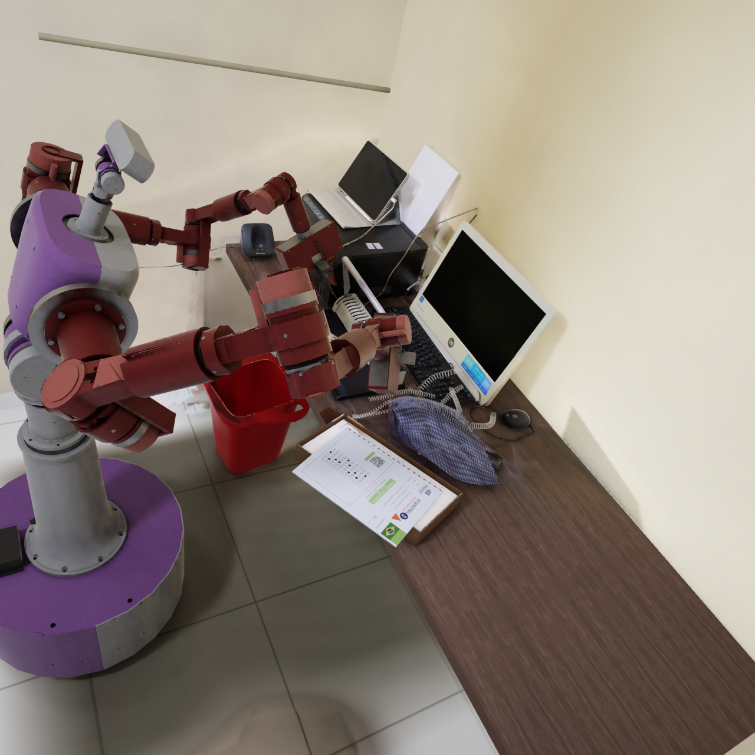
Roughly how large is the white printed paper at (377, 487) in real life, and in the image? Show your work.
Real span ≈ 27.4 cm
Edges: (321, 446), (420, 518)
Span in pixels = √((420 - 321)² + (518 - 446)²) = 122 px
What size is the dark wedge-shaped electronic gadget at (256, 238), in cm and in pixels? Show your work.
Real span ≈ 11.5 cm
Edges: (256, 222), (256, 258)
Span in pixels = 258 - 222 = 36 px
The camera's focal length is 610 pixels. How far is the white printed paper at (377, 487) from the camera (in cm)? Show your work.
Distance from the camera = focal length × real span / span in pixels = 610 × 27.4 / 122 = 137.0 cm
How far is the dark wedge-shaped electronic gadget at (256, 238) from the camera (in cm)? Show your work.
Distance from the camera = focal length × real span / span in pixels = 610 × 11.5 / 36 = 194.9 cm
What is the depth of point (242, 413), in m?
2.41
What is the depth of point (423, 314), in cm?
189.6
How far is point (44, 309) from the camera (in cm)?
101.3
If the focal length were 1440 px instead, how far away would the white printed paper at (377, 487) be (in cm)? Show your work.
Distance from the camera = focal length × real span / span in pixels = 1440 × 27.4 / 122 = 323.4 cm
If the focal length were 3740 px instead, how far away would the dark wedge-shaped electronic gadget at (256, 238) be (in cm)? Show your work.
Distance from the camera = focal length × real span / span in pixels = 3740 × 11.5 / 36 = 1194.7 cm
